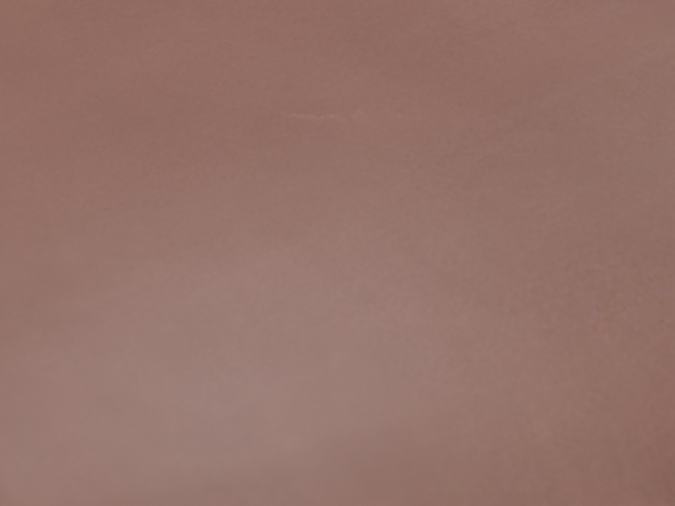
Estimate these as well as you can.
Operator: Would you say the spot at pixel (51,453) or the spot at pixel (482,215) is farther from the camera?
A: the spot at pixel (51,453)
B: the spot at pixel (482,215)
Robot: B
Operator: Where along the depth axis is the spot at pixel (443,344), counting from the camera?
A: 128.7 centimetres
B: 26.1 centimetres
C: 75.6 centimetres
D: 44.4 centimetres
Robot: D
Operator: Quick one: depth of the spot at pixel (303,352)?
A: 21.0 centimetres
B: 9.9 centimetres
C: 44.2 centimetres
D: 93.3 centimetres
Robot: C
Operator: Depth to the spot at pixel (638,90), please.
A: 52.9 centimetres
B: 26.8 centimetres
Robot: A
Operator: Could you check if the spot at pixel (256,222) is closer to the camera than 30 centimetres?
A: Yes
B: No
Robot: B
Operator: If you stretched a string from the spot at pixel (638,90) straight to the spot at pixel (51,453), how long would it be?
A: 45.2 centimetres
B: 27.4 centimetres
C: 16.6 centimetres
Robot: A
Operator: From where this photo was taken, how far away is the spot at pixel (71,109)?
A: 52.8 centimetres
B: 150.0 centimetres
C: 89.0 centimetres
D: 252.8 centimetres
Robot: A
